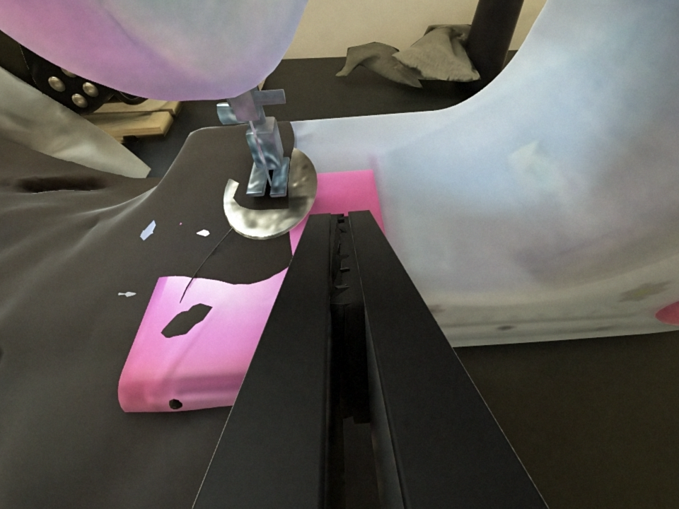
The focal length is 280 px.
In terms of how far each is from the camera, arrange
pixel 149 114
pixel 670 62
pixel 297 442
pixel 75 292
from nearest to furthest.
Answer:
pixel 297 442 < pixel 670 62 < pixel 75 292 < pixel 149 114

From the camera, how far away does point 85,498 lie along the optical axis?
0.255 feet

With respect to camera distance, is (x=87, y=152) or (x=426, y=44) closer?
(x=87, y=152)

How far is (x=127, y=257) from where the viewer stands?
11.1cm

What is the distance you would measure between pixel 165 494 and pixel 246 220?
8.8 cm

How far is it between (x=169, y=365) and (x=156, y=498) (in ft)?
0.108

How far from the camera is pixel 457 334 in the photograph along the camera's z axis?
0.126 meters

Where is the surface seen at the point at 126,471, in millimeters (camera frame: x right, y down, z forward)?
(-59, 61, 79)

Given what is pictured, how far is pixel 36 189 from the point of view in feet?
0.752

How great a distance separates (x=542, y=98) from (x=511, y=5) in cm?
23.8

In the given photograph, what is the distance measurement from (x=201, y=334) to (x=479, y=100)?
0.177 m

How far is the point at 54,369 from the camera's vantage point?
0.320 feet

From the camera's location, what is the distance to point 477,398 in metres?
0.023

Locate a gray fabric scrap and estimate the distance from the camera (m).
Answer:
[441, 39], 0.305 m

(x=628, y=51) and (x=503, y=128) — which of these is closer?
(x=628, y=51)

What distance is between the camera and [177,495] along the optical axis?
0.246 ft

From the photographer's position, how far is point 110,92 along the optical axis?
0.837ft

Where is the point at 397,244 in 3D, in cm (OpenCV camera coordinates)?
(2.3, -0.4, 10.5)
